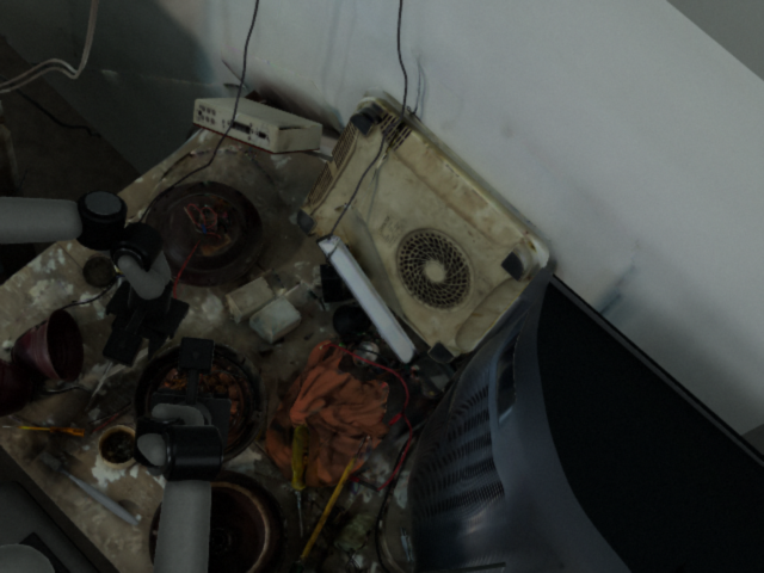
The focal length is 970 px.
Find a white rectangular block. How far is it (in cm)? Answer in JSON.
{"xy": [272, 325], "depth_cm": 155.4}
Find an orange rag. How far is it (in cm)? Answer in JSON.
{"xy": [350, 419], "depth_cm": 149.0}
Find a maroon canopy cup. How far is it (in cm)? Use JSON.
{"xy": [34, 349], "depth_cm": 143.2}
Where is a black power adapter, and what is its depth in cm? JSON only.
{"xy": [332, 279], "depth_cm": 156.1}
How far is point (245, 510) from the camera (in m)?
1.459
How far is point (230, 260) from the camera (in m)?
1.575
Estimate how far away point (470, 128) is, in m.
1.384
